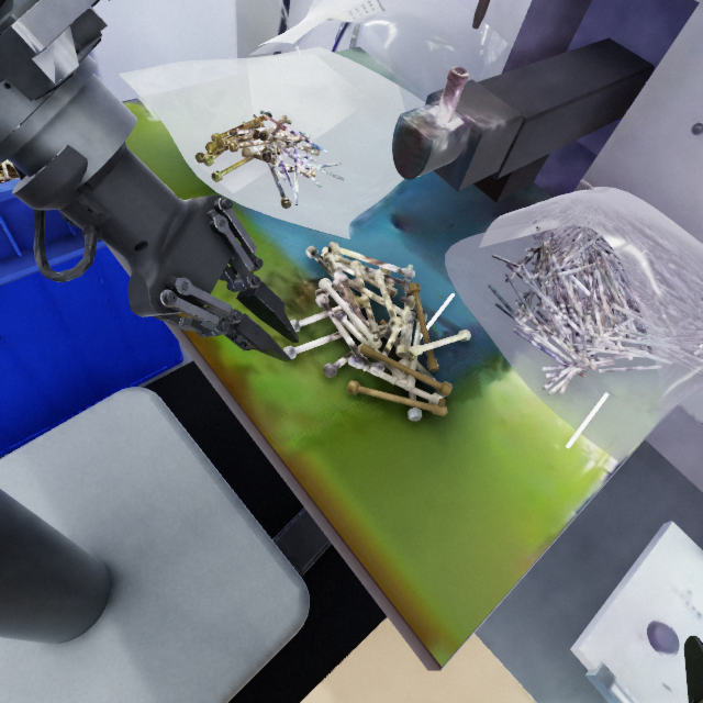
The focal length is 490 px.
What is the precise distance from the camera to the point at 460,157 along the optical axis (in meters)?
0.464

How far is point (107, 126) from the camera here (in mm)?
242

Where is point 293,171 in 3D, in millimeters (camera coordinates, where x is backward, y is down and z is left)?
(-557, -203, 65)

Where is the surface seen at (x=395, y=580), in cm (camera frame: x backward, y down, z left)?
(-34.2, 15.9, -3.1)

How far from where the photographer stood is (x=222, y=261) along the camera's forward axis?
0.324 metres

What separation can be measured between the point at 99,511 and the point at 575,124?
919 mm

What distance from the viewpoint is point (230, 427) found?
4.100ft

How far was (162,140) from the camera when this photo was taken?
55.1 cm

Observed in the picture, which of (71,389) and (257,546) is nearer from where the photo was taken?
(257,546)

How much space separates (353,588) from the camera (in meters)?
1.096

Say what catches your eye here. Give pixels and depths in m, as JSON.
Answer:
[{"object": "brown knobbed rod", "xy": [352, 387], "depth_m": 0.408}]

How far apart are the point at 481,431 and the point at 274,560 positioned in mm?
587

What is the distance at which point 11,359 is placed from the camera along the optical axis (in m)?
0.943

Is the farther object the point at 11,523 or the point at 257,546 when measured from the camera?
the point at 257,546

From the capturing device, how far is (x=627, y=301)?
1.574 feet

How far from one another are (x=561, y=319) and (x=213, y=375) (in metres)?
0.309

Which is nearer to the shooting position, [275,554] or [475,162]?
[475,162]

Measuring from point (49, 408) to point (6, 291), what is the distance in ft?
1.249
